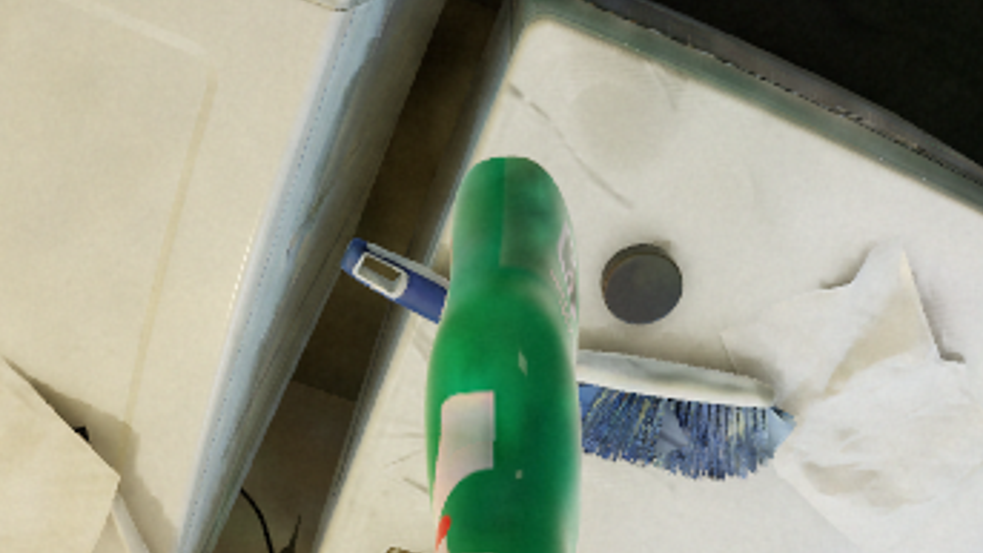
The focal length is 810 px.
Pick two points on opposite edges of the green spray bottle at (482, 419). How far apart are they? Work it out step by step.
Actual size ≈ 4.4 cm
Opposite edges: (424, 418), (581, 422)
Size in the image = √((581 − 424)² + (422 − 418)²) = 157 px
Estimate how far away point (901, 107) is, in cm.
142.3
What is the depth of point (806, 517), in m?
0.571
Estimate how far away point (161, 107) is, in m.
0.389
